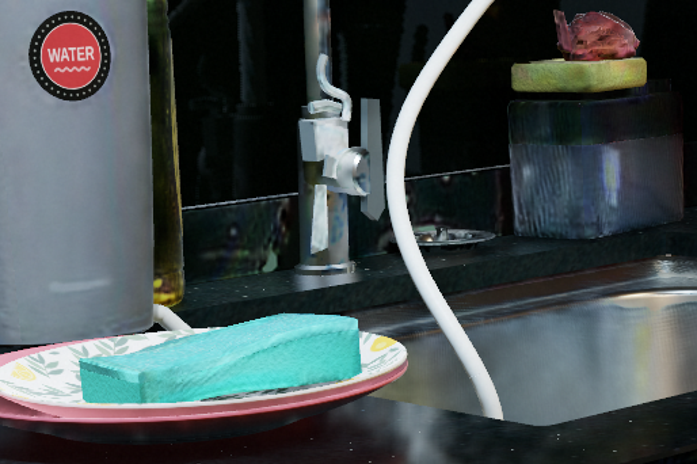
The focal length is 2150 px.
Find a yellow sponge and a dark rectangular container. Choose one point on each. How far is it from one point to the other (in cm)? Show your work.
Yellow sponge: at (579, 75), depth ≈ 158.3 cm
Dark rectangular container: at (541, 174), depth ≈ 162.5 cm
Gap in the image plane ≈ 7.5 cm
Depth gap = 162.5 - 158.3 = 4.2 cm
Total distance = sqrt(gap in the image plane^2 + depth gap^2) = sqrt(7.5^2 + 4.2^2) = 8.6 cm
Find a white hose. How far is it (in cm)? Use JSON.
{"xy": [484, 381], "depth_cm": 124.1}
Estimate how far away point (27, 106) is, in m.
1.215
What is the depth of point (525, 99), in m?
1.636
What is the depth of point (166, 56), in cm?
135.1
